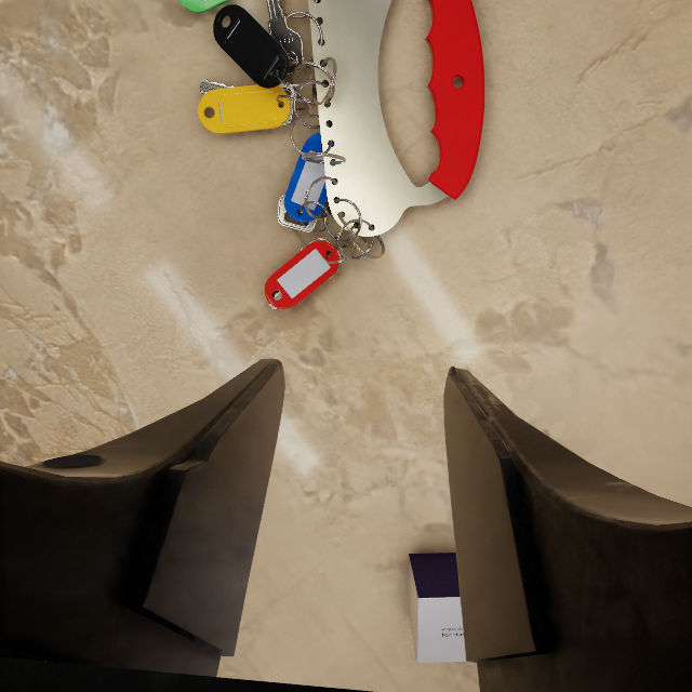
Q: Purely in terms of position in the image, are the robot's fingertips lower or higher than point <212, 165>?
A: The robot's fingertips are lower in the image.
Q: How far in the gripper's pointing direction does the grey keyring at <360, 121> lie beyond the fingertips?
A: Roughly 7.3 inches ahead of the tips.
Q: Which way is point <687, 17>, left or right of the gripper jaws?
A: That's right.
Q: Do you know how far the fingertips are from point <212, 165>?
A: 8.0 inches from the fingertips.
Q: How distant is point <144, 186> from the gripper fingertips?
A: It measures 8.6 inches.
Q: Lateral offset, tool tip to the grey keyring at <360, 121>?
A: From here, 0.3 inches to the left.
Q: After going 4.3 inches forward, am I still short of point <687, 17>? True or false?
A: True.
